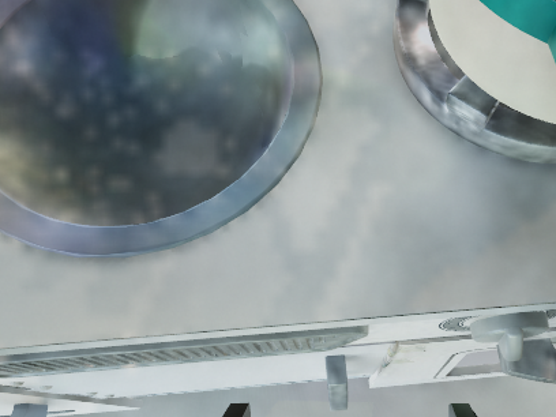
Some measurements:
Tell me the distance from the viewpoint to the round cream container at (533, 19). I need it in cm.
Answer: It's roughly 13.8 centimetres from the lens.
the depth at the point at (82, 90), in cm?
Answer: I'd say 29.3 centimetres.
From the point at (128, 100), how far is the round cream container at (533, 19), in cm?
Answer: About 22.7 centimetres, straight-line.
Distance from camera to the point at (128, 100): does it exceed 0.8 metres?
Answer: No.
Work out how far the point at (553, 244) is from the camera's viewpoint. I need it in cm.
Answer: Roughly 18.5 centimetres.
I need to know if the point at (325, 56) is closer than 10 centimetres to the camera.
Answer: No.
